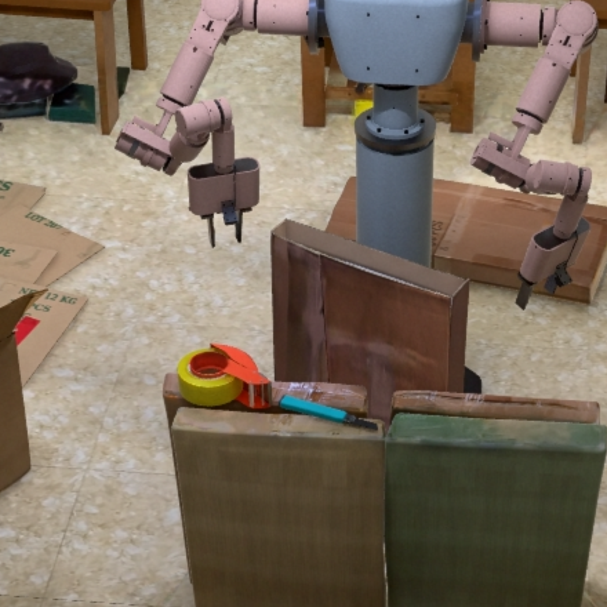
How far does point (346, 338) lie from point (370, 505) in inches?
19.77

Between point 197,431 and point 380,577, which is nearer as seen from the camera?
point 197,431

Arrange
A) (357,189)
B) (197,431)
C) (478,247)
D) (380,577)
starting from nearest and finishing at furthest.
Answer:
(197,431) → (380,577) → (357,189) → (478,247)

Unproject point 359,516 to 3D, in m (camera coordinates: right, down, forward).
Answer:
(0.112, 0.428, 3.689)

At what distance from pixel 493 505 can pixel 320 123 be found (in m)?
2.334

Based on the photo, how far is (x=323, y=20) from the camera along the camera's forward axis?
3.942 m

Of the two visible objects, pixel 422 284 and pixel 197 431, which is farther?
pixel 422 284

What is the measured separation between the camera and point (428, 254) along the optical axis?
4.278 meters

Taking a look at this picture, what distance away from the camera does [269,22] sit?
155.80 inches

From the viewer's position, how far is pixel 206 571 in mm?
3907

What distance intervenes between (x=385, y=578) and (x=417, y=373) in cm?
44.7

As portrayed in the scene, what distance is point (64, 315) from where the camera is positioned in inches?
194.50

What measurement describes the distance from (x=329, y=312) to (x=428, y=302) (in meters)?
0.274

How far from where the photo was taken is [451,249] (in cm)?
507.1

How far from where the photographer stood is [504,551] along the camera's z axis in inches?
148.36

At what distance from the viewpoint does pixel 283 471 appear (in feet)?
11.804

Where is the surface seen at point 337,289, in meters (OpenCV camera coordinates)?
(0.073, -0.031, 3.981)
